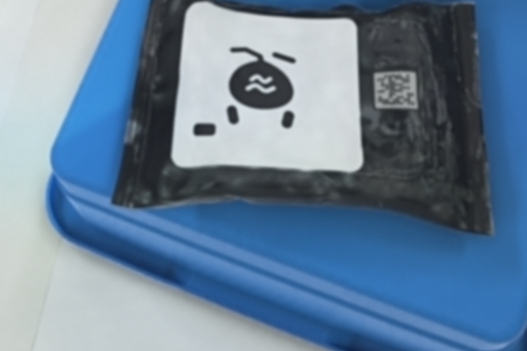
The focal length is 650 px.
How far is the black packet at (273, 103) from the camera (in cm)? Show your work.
True size ≈ 12.6 cm
Opposite edges: (133, 93), (482, 118)
Apparent size = √((482 − 133)² + (118 − 93)²) = 350 px
Depth = focal length × true size ÷ apparent size = 650 × 12.6 ÷ 350 = 23.4 cm
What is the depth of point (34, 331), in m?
0.32
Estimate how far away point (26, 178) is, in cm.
34.0
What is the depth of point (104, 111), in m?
0.26
